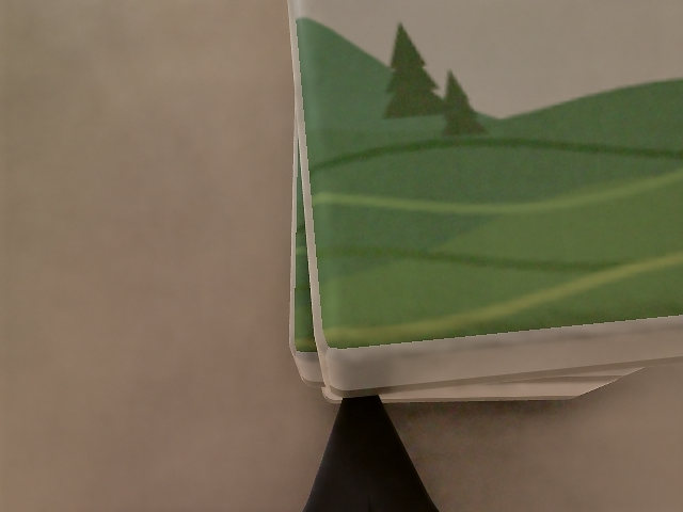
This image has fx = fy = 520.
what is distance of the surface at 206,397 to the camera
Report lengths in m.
0.117m
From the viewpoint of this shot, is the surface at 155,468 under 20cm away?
yes
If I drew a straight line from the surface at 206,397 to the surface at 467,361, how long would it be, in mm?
81mm
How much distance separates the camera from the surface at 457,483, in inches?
4.3in
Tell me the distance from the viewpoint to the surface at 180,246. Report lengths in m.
0.132m
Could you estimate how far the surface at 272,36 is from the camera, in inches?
6.4in
